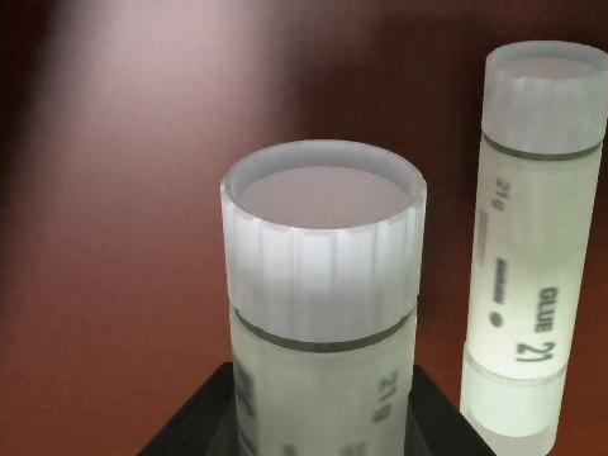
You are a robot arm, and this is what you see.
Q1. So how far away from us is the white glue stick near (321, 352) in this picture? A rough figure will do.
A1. Around 9 centimetres.

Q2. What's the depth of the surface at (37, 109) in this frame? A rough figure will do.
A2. It's roughly 17 centimetres from the lens.

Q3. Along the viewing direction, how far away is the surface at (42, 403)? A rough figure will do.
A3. About 21 centimetres.

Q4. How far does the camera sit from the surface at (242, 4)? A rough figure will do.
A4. Around 16 centimetres.

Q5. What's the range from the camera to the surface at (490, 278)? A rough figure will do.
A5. I'd say 16 centimetres.

